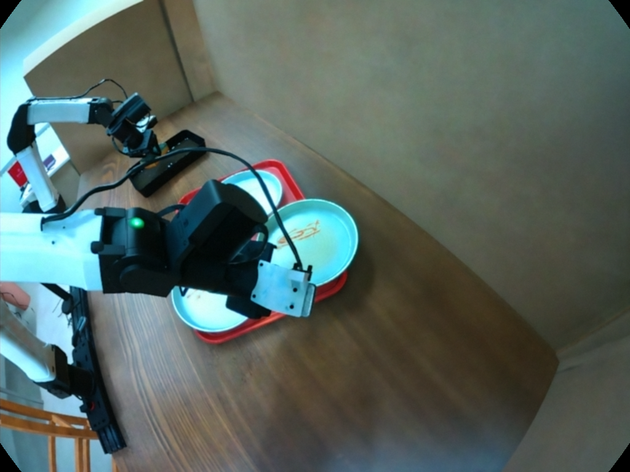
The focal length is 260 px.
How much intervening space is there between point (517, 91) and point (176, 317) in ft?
2.126

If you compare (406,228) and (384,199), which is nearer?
(406,228)

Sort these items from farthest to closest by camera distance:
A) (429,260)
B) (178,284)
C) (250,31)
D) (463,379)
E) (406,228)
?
1. (250,31)
2. (406,228)
3. (429,260)
4. (463,379)
5. (178,284)

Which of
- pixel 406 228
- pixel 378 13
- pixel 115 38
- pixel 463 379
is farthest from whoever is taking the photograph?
pixel 115 38

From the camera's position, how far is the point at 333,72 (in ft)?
1.452

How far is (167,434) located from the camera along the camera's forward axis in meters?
0.308

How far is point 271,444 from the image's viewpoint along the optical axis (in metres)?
0.304

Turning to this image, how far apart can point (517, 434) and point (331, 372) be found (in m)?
0.353

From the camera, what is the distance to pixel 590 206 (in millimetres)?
185

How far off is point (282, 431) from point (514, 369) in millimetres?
401

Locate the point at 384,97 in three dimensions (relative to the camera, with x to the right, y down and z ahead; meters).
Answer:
(0.118, -0.235, 0.386)

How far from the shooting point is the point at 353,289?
447 millimetres

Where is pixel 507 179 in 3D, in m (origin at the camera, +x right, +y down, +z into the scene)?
(0.265, -0.078, 0.283)

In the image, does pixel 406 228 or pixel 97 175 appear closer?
pixel 406 228

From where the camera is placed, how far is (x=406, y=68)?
31.4cm

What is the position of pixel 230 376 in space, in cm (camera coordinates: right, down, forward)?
(-14.1, 23.4, 37.3)

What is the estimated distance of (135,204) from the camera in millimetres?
658

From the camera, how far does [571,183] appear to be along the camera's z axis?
199mm

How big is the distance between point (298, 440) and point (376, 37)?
628 mm

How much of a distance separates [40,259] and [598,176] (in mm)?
553

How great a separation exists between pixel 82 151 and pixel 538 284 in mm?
1601

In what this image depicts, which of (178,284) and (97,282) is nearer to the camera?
(97,282)

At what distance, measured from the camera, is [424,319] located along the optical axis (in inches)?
15.70
